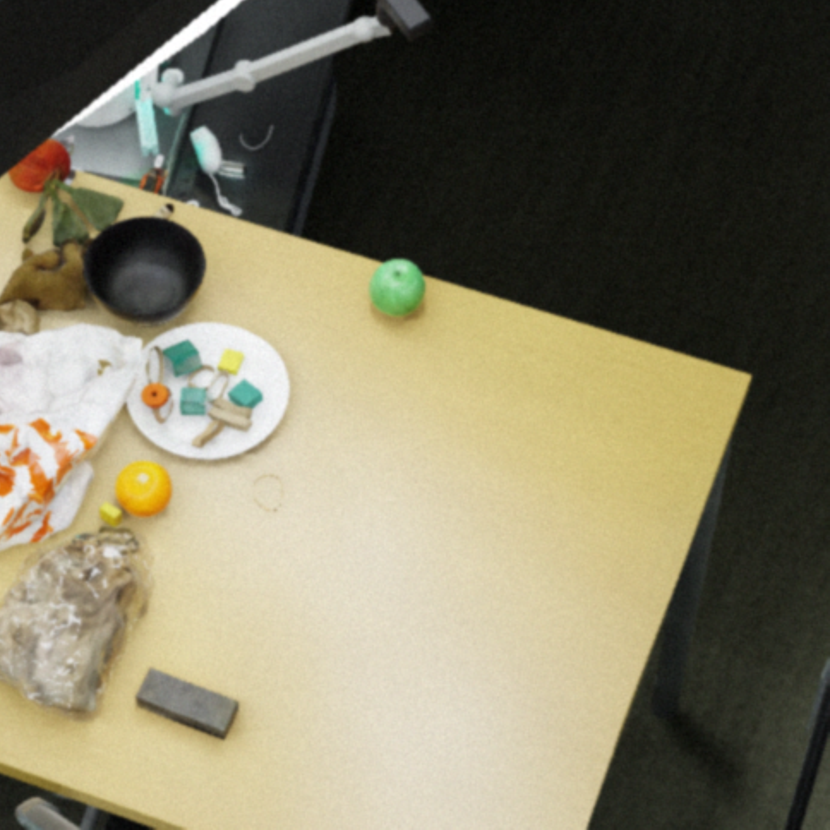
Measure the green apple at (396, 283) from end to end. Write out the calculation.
Actual span ≈ 8.1 cm
Edges: (396, 259), (396, 317)
Apparent span = 317 − 259 = 58 px
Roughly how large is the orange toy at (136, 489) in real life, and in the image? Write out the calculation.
Actual span ≈ 7.7 cm
Edges: (115, 489), (173, 489)
Apparent span = 173 − 115 = 58 px
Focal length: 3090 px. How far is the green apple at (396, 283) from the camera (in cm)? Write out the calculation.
Distance = focal length × actual span / apparent span = 3090 × 8.1 / 58 = 431.5 cm
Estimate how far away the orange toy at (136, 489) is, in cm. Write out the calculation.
Distance = focal length × actual span / apparent span = 3090 × 7.7 / 58 = 410.2 cm
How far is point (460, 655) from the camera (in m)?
4.018
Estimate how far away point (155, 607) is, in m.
4.064
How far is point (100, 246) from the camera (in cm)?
434.9
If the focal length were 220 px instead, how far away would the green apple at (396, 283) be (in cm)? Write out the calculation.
Distance = focal length × actual span / apparent span = 220 × 8.1 / 58 = 30.7 cm
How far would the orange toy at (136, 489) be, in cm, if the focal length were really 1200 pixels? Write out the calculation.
Distance = focal length × actual span / apparent span = 1200 × 7.7 / 58 = 159.3 cm
